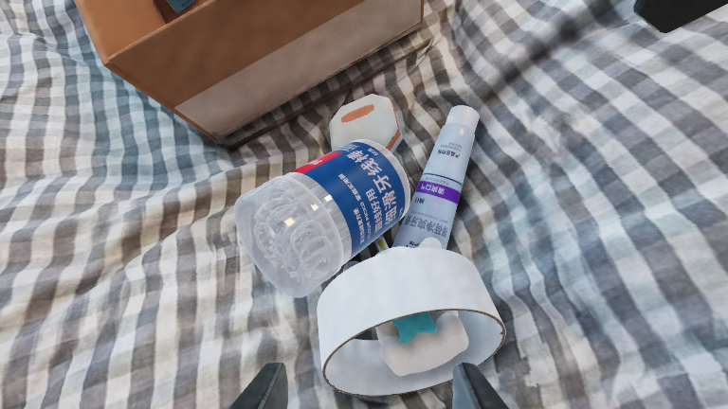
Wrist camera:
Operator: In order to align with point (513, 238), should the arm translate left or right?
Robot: right
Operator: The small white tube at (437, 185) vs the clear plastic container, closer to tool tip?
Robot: the clear plastic container
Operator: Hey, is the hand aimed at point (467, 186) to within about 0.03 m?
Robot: nope
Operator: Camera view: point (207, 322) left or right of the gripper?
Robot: left
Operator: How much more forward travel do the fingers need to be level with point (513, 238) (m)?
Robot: 0.108 m
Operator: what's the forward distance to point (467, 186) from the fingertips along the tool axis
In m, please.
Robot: 0.155 m
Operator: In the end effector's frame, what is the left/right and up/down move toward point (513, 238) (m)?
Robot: right: 0.081 m and down: 0.023 m
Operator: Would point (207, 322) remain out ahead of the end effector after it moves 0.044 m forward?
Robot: yep
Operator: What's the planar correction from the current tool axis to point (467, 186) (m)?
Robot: right: 0.066 m and down: 0.011 m
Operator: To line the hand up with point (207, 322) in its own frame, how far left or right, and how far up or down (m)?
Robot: left: 0.089 m and down: 0.060 m
